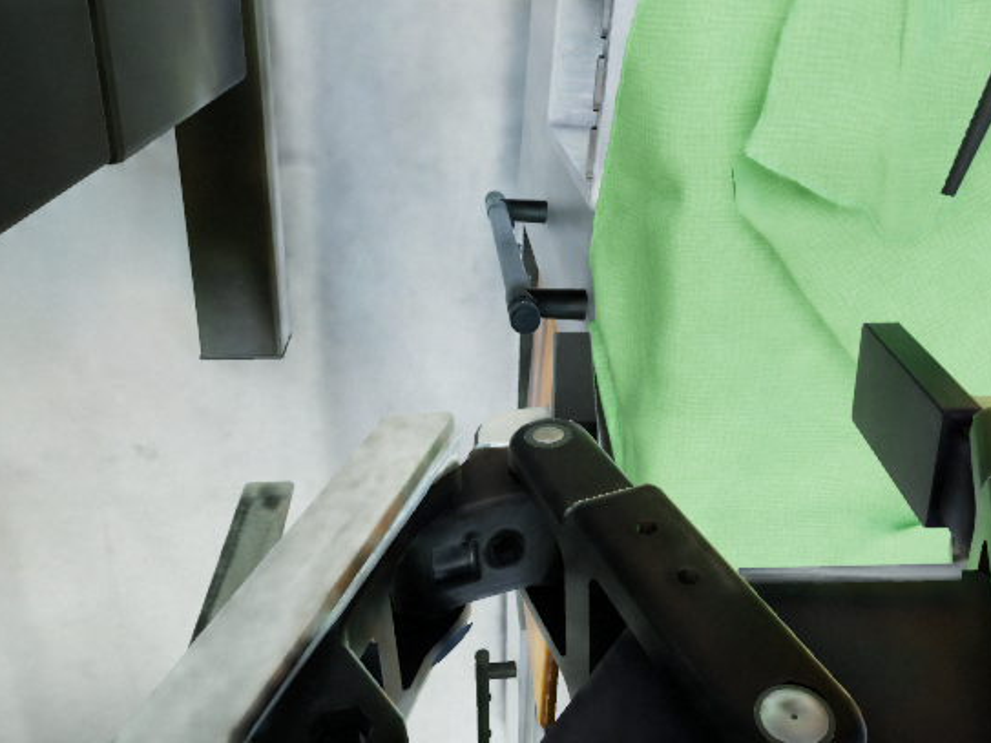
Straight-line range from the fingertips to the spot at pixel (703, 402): 8.5 centimetres.
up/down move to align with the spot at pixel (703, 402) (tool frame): 4.7 centimetres down.
